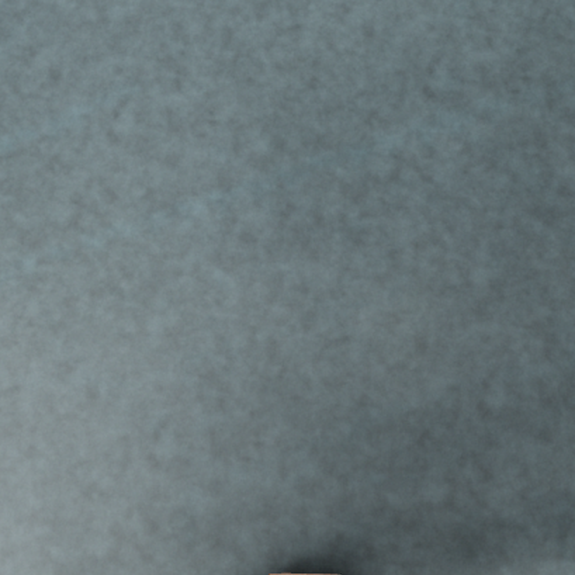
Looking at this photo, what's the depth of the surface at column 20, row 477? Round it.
About 15 centimeters
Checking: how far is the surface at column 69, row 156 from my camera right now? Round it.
About 16 centimeters
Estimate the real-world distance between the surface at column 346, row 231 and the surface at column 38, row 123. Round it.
About 8 centimeters
